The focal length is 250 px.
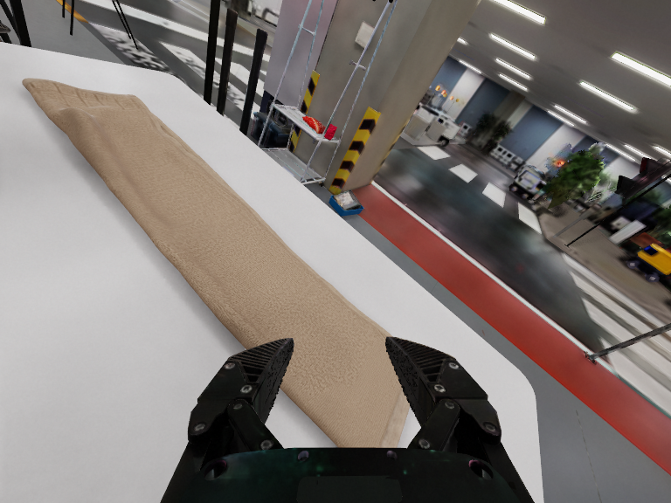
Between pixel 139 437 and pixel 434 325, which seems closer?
pixel 139 437

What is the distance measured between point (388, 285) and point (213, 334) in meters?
0.313

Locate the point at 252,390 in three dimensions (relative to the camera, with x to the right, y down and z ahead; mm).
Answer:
(-38, 65, 115)

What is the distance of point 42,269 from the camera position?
256mm

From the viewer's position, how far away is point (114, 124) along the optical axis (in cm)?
44.5

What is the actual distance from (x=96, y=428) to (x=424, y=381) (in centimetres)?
26.0

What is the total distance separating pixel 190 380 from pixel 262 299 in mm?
116

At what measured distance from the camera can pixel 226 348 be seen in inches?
10.97

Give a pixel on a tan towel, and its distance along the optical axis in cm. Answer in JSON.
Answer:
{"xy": [335, 375], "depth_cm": 29.9}

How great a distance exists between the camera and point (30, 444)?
0.179 meters

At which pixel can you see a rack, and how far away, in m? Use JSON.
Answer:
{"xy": [321, 138], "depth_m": 1.858}

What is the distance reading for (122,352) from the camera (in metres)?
0.237

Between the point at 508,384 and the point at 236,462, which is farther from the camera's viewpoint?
the point at 508,384

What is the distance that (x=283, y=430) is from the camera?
249 millimetres

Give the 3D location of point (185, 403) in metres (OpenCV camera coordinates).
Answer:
(-0.141, 0.143, 0.231)

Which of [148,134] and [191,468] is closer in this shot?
[191,468]

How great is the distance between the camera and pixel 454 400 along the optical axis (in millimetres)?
108

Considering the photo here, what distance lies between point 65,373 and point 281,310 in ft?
0.659

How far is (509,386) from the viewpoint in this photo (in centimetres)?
43.1
